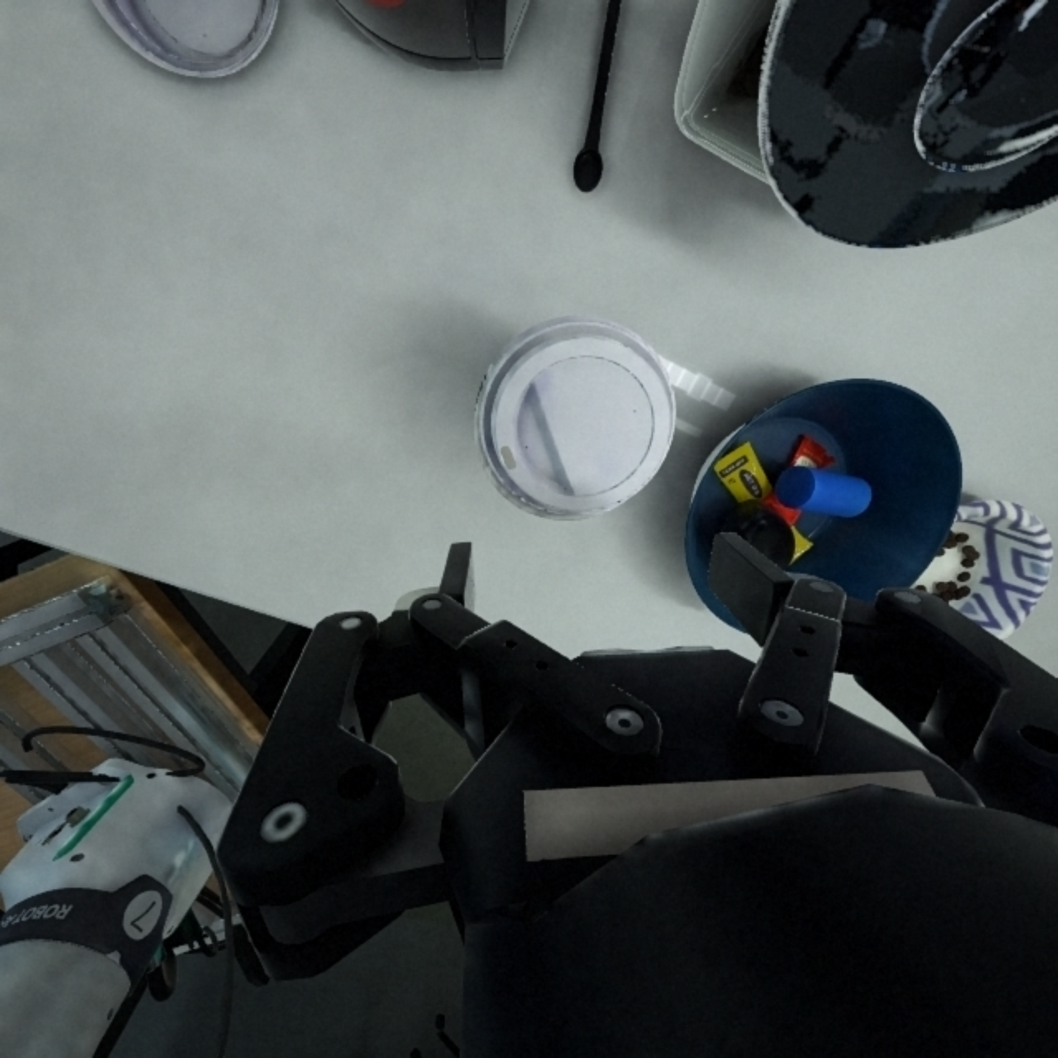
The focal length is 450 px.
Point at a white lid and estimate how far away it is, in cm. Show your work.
Pixel: (600, 438)
Edges: (573, 315), (582, 513)
Size in pixels = √((582 − 573)² + (513 − 315)²) = 198 px
Real size ≈ 8.4 cm
Depth = focal length × real size ÷ size in pixels = 450 × 8.4 ÷ 198 = 19.1 cm
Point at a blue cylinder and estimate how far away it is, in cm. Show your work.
Pixel: (810, 485)
Edges: (775, 483), (871, 499)
Size in pixels = √((871 − 775)² + (499 − 483)²) = 97 px
Real size ≈ 6.6 cm
Depth = focal length × real size ÷ size in pixels = 450 × 6.6 ÷ 97 = 30.6 cm
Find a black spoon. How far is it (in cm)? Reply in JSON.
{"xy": [592, 176], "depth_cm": 26.4}
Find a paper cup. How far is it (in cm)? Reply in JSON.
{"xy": [569, 518], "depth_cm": 22.3}
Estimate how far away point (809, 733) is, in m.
0.07
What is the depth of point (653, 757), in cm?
6.9
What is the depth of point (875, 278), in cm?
29.4
